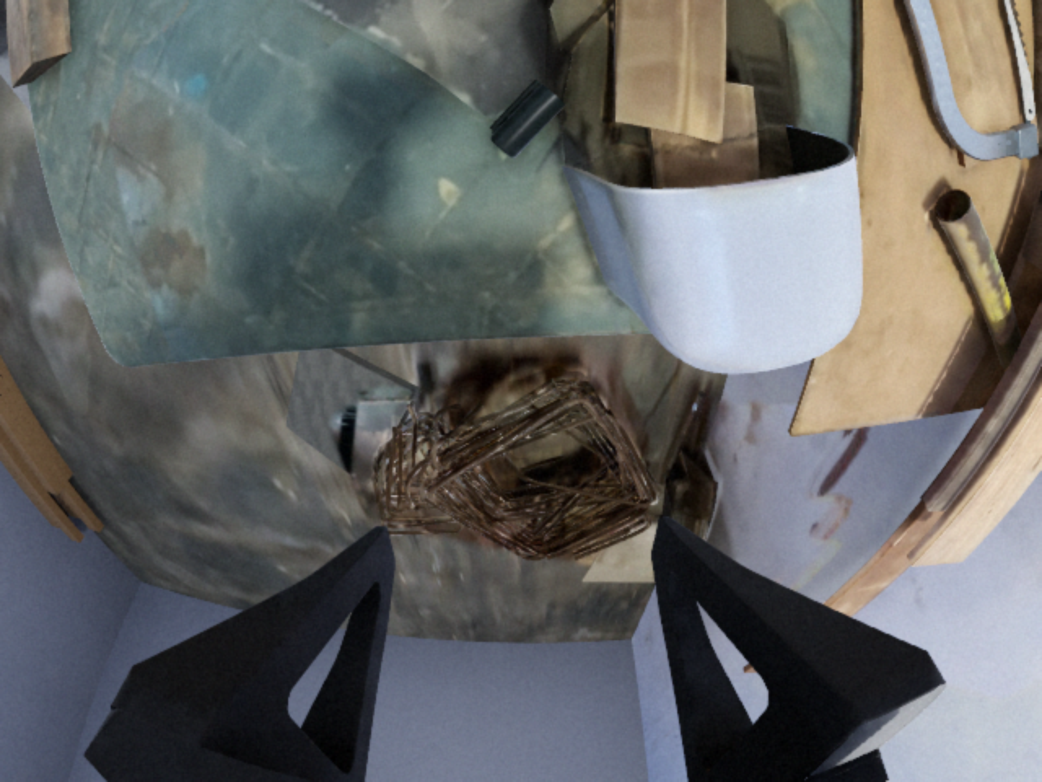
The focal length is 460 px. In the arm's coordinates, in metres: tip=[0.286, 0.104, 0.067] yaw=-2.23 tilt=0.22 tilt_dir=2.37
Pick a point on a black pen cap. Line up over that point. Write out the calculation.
Black pen cap: at (526, 105)
Going straight down, the gripper lands at: (526, 295)
Offset right in the picture ≈ 0.001 m
Offset up in the picture ≈ 0.094 m
Picture right, in the arm's axes = (cos(yaw), sin(yaw)) = (cos(-2.23), sin(-2.23)) = (-0.612, -0.790)
Picture up, in the arm's axes = (-sin(yaw), cos(yaw)) = (0.790, -0.612)
Move = offset right × picture right + offset up × picture up = 0.001 × (-0.612, -0.790) + 0.094 × (0.790, -0.612) = (0.074, -0.058) m
New position = tip + move = (0.286, 0.104) + (0.074, -0.058) = (0.360, 0.046) m
Length of the move = √(0.074² + (-0.058)²) = 0.094 m
Lined up before moving (within 0.02 m)? 0.094 ≥ 0.02, so no
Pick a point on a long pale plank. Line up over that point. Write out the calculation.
Long pale plank: at (963, 520)
Going straight down, the gripper lands at: (526, 295)
Offset right in the picture ≈ 0.345 m
Offset up in the picture ≈ -0.124 m
Picture right, in the arm's axes = (cos(yaw), sin(yaw)) = (cos(-2.23), sin(-2.23)) = (-0.612, -0.790)
Picture up, in the arm's axes = (-sin(yaw), cos(yaw)) = (0.790, -0.612)
Move = offset right × picture right + offset up × picture up = 0.345 × (-0.612, -0.790) + (-0.124) × (0.790, -0.612) = (-0.309, -0.197) m
New position = tip + move = (0.286, 0.104) + (-0.309, -0.197) = (-0.023, -0.093) m
Length of the move = √((-0.309)² + (-0.197)²) = 0.366 m
Lined up before moving (within 0.02 m)? 0.366 ≥ 0.02, so no
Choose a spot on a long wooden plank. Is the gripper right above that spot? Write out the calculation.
Long wooden plank: at (963, 471)
Going straight down, the gripper lands at: (526, 295)
Offset right in the picture ≈ 0.313 m
Offset up in the picture ≈ -0.079 m
Picture right, in the arm's axes = (cos(yaw), sin(yaw)) = (cos(-2.23), sin(-2.23)) = (-0.612, -0.790)
Picture up, in the arm's axes = (-sin(yaw), cos(yaw)) = (0.790, -0.612)
Move = offset right × picture right + offset up × picture up = 0.313 × (-0.612, -0.790) + (-0.079) × (0.790, -0.612) = (-0.254, -0.199) m
New position = tip + move = (0.286, 0.104) + (-0.254, -0.199) = (0.032, -0.095) m
Length of the move = √((-0.254)² + (-0.199)²) = 0.323 m
Lined up (within 0.02 m)? 0.323 ≥ 0.02, so no
